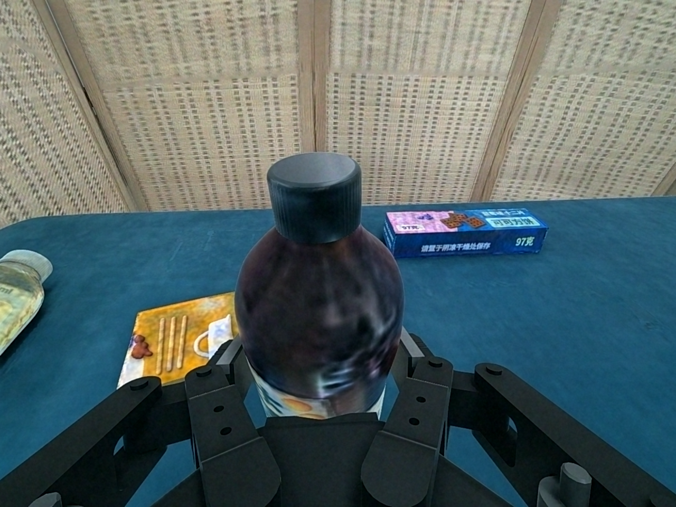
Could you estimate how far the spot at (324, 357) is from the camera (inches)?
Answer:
3.4
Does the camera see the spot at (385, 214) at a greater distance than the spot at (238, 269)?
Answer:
yes
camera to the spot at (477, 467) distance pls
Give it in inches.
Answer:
8.0
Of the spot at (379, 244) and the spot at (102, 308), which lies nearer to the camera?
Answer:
spot at (379, 244)
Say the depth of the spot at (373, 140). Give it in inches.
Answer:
27.9
